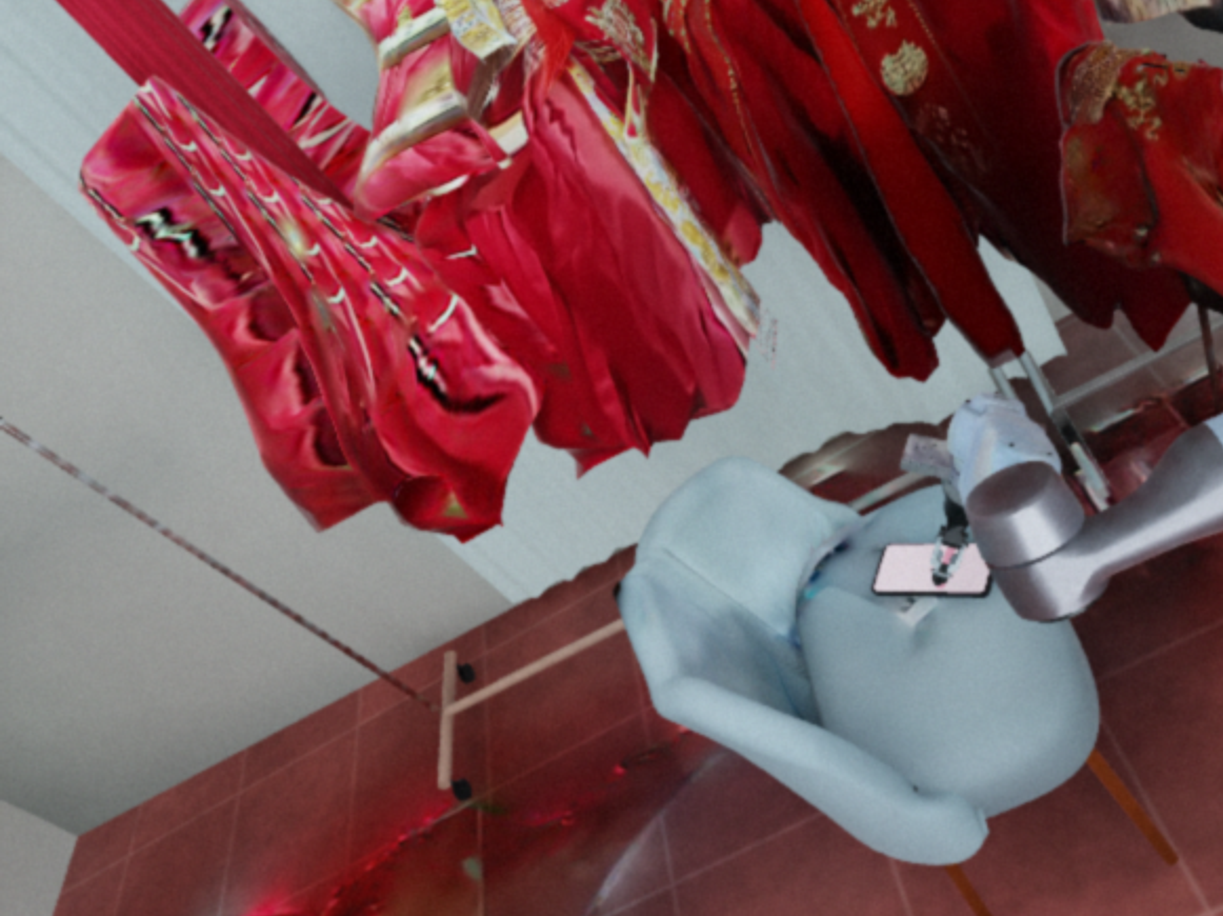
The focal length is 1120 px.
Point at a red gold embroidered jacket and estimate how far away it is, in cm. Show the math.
Location: (1163, 186)
Edges: (1174, 269), (1216, 67)
Size in the image = √((1216 − 1174)² + (269 − 67)²) = 206 px
Physical size ≈ 24.9 cm
Distance from the camera = focal length × physical size ÷ size in the image = 1120 × 24.9 ÷ 206 = 135.4 cm
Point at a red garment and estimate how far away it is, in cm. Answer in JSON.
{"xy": [619, 327], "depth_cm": 155.7}
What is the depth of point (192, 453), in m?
2.473
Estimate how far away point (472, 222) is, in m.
1.458
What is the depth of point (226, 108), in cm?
150.1
